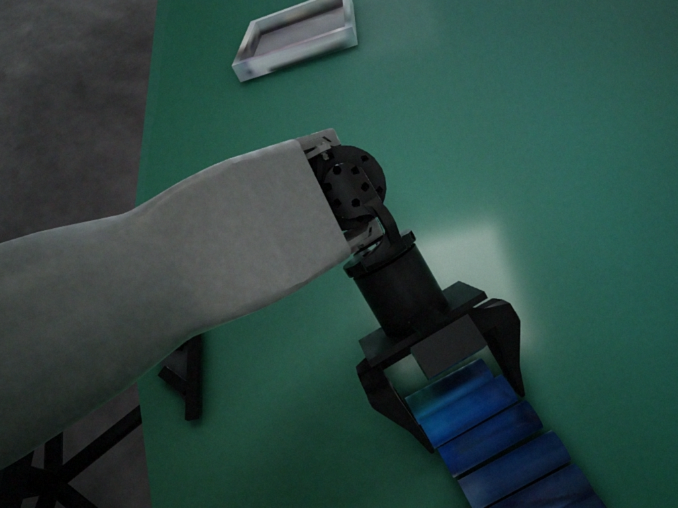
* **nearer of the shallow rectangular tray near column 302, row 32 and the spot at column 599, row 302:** The spot at column 599, row 302.
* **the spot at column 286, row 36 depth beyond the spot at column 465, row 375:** 348 mm.
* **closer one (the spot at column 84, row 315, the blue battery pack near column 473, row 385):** The spot at column 84, row 315.
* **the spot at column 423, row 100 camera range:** 654 mm.
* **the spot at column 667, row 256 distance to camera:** 472 mm.
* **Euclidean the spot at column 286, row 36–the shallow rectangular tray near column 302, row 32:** 25 mm.
